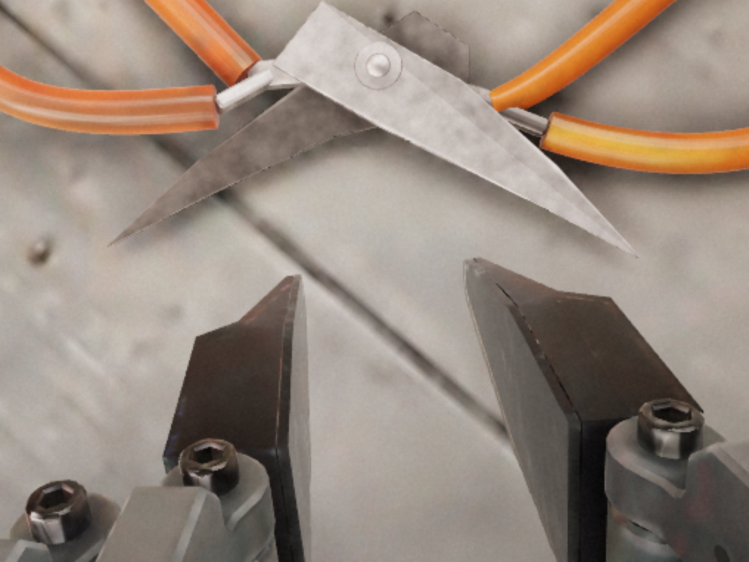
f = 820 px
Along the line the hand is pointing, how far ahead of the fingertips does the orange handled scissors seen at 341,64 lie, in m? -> Roughly 0.065 meters.
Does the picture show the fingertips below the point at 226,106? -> Yes.
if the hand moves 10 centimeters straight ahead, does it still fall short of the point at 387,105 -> No.
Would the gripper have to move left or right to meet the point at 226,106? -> Left.
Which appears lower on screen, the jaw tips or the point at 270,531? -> The point at 270,531.
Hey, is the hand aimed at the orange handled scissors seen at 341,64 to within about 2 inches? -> Yes.
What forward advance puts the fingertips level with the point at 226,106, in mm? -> Roughly 60 millimeters.
